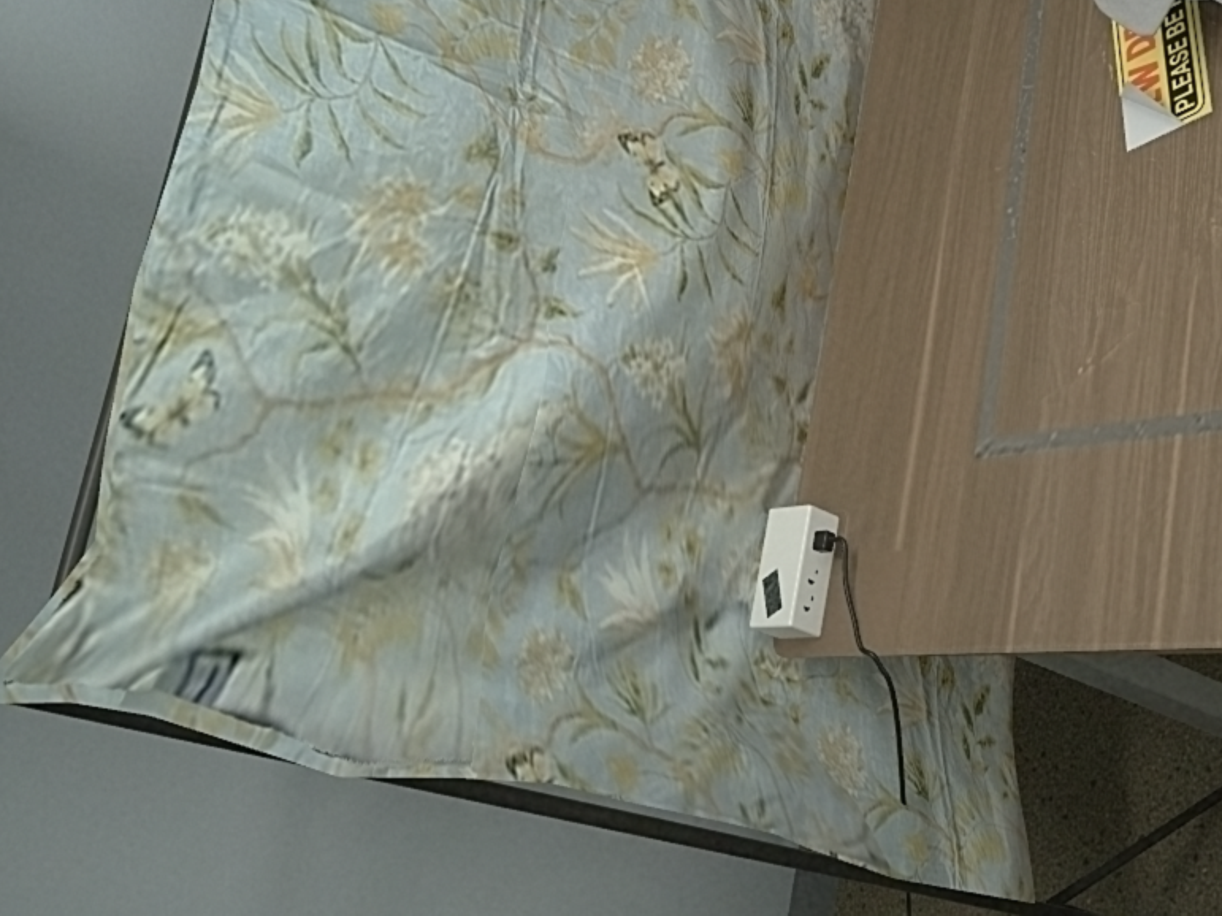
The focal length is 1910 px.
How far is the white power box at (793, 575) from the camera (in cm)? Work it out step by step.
Real size ≈ 14.8 cm
Opposite edges: (783, 638), (805, 505)
Size in pixels = √((805 - 783)² + (638 - 505)²) = 135 px
Depth = focal length · real size / size in pixels = 1910 · 14.8 / 135 = 209.4 cm
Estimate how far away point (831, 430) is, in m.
2.205
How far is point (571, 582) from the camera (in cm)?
191.2
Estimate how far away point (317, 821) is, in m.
2.572
